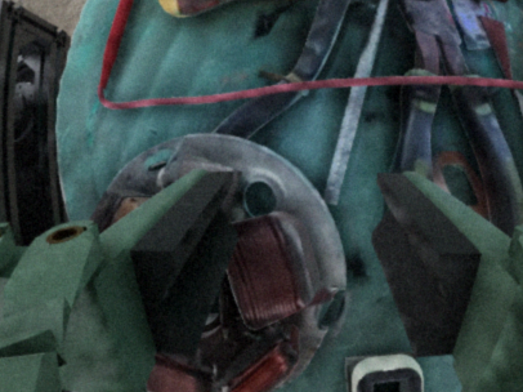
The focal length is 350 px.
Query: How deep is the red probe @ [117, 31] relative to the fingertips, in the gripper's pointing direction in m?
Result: 0.078
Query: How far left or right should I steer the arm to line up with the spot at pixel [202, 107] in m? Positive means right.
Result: -0.047
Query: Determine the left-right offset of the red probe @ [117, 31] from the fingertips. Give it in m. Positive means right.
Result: -0.097
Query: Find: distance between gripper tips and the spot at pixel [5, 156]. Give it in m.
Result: 0.357
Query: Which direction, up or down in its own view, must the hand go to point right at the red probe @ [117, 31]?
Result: up
